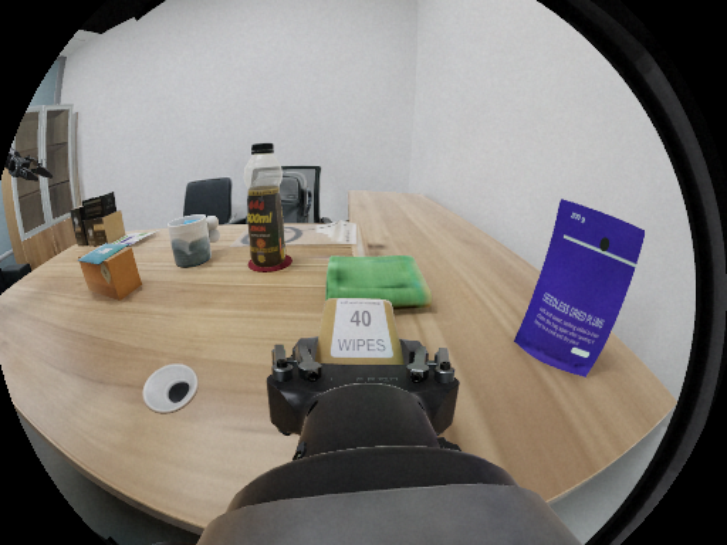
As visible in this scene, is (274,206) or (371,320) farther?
(274,206)

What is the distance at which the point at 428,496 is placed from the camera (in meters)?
0.02

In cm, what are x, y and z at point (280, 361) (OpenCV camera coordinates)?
(-3.9, 4.1, 11.1)

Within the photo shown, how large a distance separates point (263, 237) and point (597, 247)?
507 millimetres

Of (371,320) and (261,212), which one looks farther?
(261,212)

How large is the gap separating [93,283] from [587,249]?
32.30 inches

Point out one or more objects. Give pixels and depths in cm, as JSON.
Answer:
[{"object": "orange box", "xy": [122, 271], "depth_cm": 32.6}, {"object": "mug", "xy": [202, 232], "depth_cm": 45.6}, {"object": "flat rectangular sheet", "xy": [324, 232], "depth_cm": 68.6}, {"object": "purple package", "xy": [575, 254], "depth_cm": 23.5}, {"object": "plastic bottle", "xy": [267, 188], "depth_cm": 40.9}]

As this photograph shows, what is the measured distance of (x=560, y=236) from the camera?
0.809 feet

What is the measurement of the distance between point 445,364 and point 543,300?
24.9 cm

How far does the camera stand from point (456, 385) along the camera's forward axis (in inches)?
4.24

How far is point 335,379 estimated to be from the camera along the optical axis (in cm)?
11.4

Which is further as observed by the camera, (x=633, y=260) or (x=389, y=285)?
(x=389, y=285)

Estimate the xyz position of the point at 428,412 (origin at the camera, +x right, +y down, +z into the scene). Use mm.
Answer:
(26, 57, 93)

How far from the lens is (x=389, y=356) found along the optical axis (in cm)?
18.4

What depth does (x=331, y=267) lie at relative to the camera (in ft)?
1.39

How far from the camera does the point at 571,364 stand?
23.9 centimetres

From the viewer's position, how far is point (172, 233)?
417 mm

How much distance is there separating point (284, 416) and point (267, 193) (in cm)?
39.6
